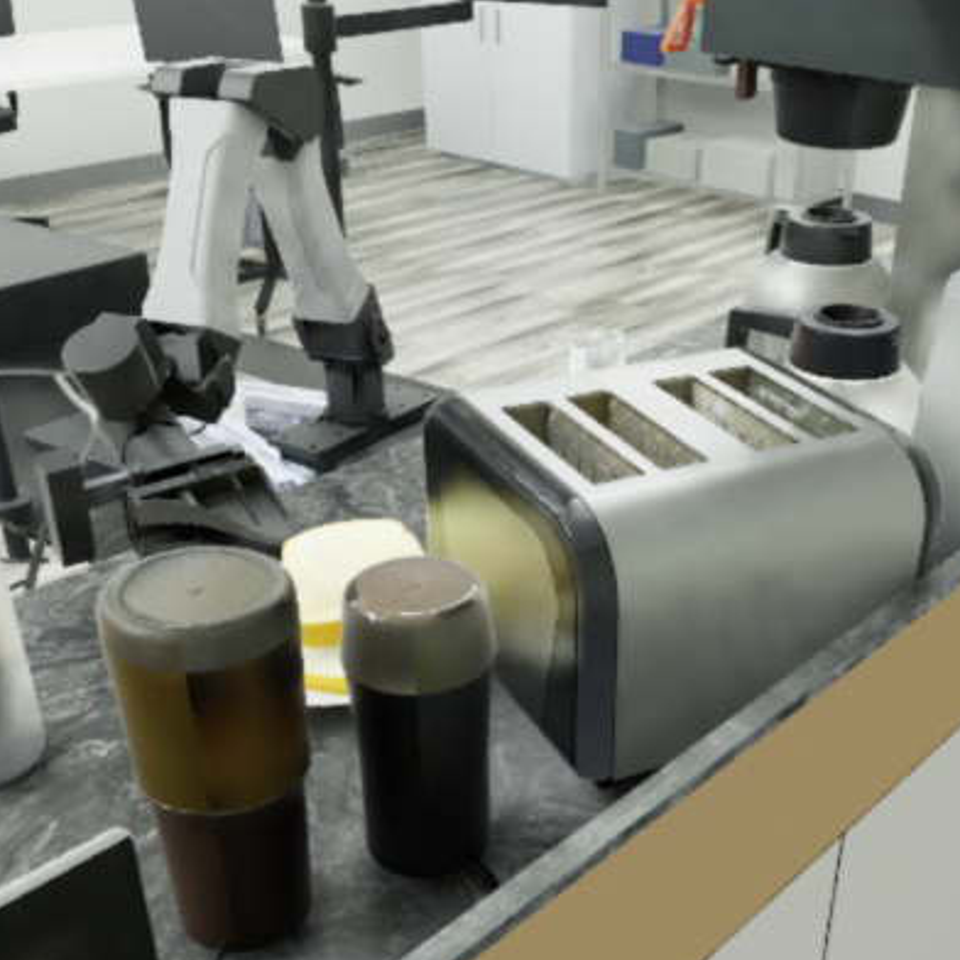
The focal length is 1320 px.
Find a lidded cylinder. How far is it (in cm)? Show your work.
Location: (437, 753)
Opposite edges: (418, 555), (418, 878)
Size in the image = 878 - 555 = 323 px
Real size ≈ 18.4 cm
Depth = focal length * real size / size in the image = 1320 * 18.4 / 323 = 75.2 cm
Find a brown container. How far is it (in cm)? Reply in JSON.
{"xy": [187, 728], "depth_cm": 61.4}
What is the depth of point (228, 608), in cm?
61.0
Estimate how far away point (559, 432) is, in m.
0.889
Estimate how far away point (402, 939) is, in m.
0.720
